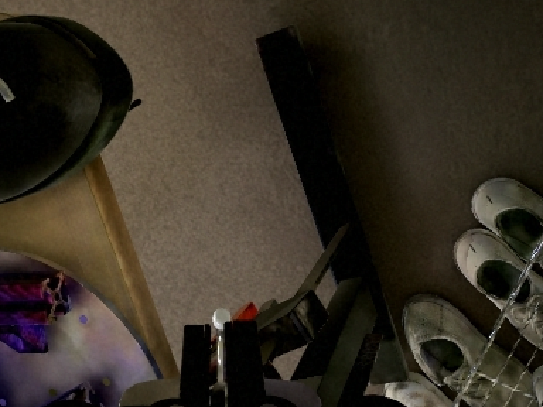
The real-world distance between the point at (297, 55) and the point at (533, 223) is approximately 491 mm.
The depth at the point at (77, 341) is 396 mm.
The camera is separated from the point at (533, 223) by 1192 mm.
When the point at (297, 55) and the point at (81, 293) are compared by camera distance, the farther is the point at (297, 55).
From the viewpoint of this photo, the point at (325, 168) is 1238 mm away.
The point at (299, 119) has a depth from the camera of 1231 mm.
